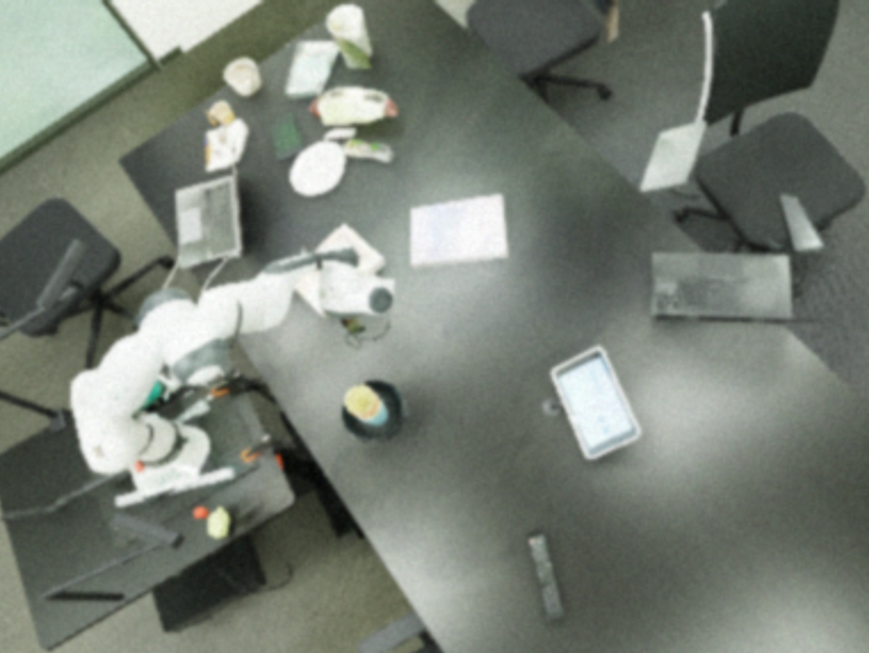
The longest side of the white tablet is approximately twenty-six centimetres.
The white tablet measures sixteen centimetres across.
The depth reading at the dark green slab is two hundred twenty-seven centimetres.
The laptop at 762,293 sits one hundred eighty-four centimetres from the camera.
